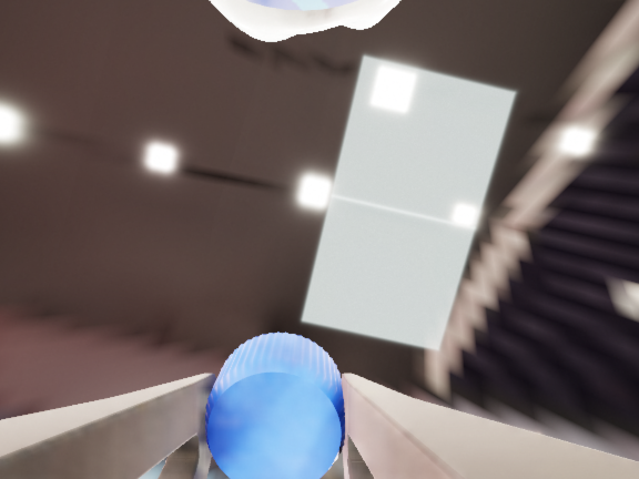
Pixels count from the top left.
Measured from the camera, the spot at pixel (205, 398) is 3.1in away.
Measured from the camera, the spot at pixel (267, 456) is 3.1in away.
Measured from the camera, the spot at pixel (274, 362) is 3.0in away.
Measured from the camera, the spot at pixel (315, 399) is 3.0in away.
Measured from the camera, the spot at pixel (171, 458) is 2.9in away.
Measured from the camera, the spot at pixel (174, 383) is 2.8in away.
